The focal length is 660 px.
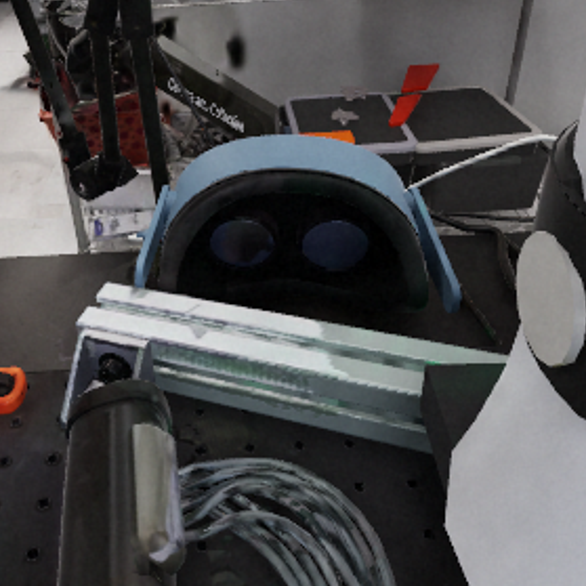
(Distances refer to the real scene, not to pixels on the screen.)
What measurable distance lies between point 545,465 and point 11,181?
7.059 feet

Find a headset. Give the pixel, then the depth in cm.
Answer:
(370, 255), 43.7 cm

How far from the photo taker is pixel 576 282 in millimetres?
165

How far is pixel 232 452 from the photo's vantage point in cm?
34.8

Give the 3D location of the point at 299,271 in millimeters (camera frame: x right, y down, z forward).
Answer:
(1, -18, 465)

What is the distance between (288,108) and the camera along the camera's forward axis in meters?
1.677

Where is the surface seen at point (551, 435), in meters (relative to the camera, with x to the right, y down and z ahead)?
(0.067, 0.036, 0.196)

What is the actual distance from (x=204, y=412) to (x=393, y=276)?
6.06 inches

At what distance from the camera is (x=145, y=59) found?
0.417 meters

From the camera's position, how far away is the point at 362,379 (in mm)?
336

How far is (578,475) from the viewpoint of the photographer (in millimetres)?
189

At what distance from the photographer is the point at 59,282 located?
47.1cm

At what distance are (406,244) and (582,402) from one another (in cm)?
22.2

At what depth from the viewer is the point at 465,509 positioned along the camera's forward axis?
0.244 meters
